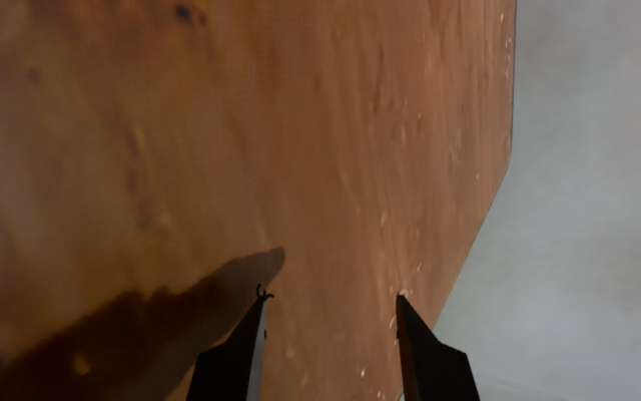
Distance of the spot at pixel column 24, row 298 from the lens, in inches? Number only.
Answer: 4.2
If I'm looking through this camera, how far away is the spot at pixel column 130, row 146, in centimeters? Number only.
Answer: 12.2
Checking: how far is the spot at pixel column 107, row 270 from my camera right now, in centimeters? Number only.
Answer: 12.2
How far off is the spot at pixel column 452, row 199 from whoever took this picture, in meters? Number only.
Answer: 0.340
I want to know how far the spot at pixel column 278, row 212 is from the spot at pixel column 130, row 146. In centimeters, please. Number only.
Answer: 6.4
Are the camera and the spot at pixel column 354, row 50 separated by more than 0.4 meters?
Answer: no
